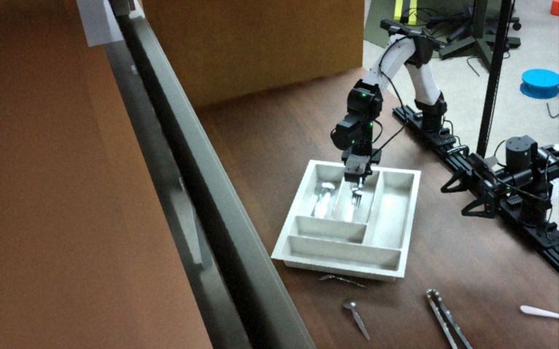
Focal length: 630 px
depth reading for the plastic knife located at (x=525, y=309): 1.5 m
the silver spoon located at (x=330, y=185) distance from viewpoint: 1.9 m
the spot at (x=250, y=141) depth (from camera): 2.1 m
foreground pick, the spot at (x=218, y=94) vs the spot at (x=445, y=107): The spot at (x=445, y=107)
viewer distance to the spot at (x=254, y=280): 1.1 m
